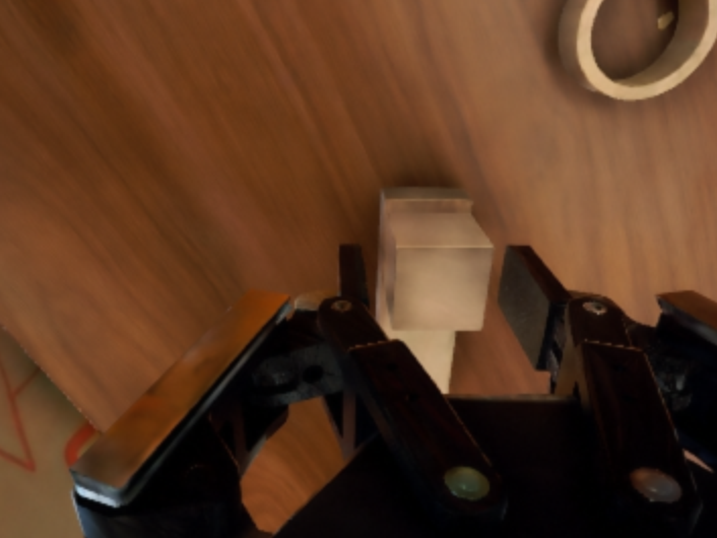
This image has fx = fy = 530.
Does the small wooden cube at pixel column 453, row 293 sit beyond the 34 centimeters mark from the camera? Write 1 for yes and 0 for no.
0
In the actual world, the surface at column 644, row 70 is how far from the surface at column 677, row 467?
about 14.2 centimeters
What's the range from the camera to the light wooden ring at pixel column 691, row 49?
about 16.1 centimeters
